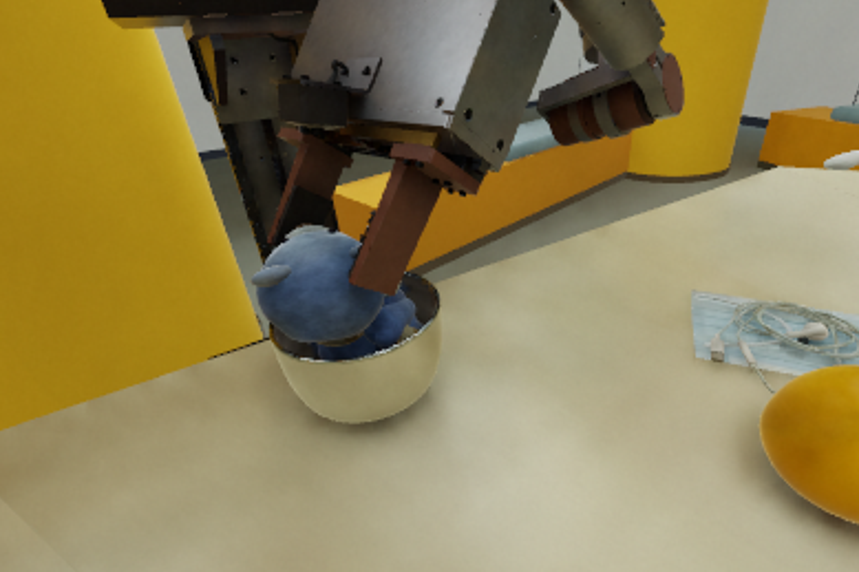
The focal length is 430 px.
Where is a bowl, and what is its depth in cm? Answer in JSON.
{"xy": [365, 398], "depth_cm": 25.0}
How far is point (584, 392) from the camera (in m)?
0.293
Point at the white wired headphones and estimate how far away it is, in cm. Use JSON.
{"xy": [822, 332], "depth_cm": 30.9}
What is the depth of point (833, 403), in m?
0.198
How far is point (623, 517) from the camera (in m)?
0.216
